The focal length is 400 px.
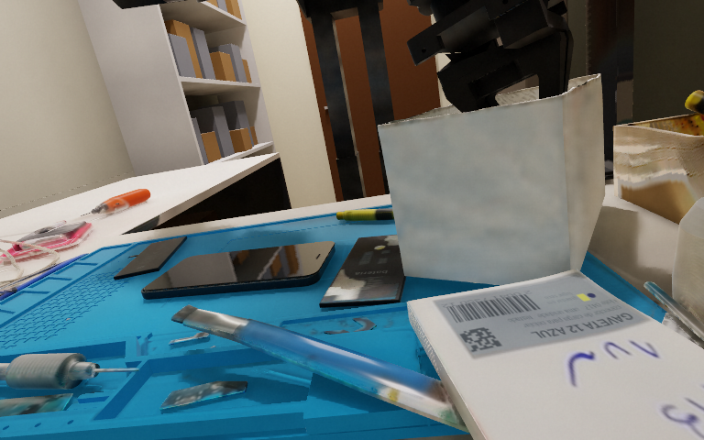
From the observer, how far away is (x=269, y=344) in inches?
6.41

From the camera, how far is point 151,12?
1.504m

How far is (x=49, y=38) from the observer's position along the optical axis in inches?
53.41

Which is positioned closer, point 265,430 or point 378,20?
point 265,430

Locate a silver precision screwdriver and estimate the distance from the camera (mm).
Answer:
(70, 374), 192 mm

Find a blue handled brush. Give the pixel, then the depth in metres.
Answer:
[422, 401], 0.129 metres

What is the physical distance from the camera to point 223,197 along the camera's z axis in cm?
143.4

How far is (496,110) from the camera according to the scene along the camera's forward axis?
7.25 inches

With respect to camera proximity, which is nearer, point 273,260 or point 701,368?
point 701,368

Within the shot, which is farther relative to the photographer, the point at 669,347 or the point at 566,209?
the point at 566,209

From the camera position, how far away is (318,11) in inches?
31.15

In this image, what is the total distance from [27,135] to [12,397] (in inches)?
53.50

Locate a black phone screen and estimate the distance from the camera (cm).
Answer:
(275,260), 30.1 cm

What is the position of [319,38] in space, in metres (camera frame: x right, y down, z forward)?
(-0.065, -0.364, 0.806)

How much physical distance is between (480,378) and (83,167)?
5.436 ft

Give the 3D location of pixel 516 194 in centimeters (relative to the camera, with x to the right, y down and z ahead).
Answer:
(7.9, -1.2, 19.2)

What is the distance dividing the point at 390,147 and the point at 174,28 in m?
1.870

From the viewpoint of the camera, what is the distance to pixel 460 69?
234 mm

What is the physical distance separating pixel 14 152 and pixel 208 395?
4.572 feet

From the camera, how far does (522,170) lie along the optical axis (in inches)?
7.35
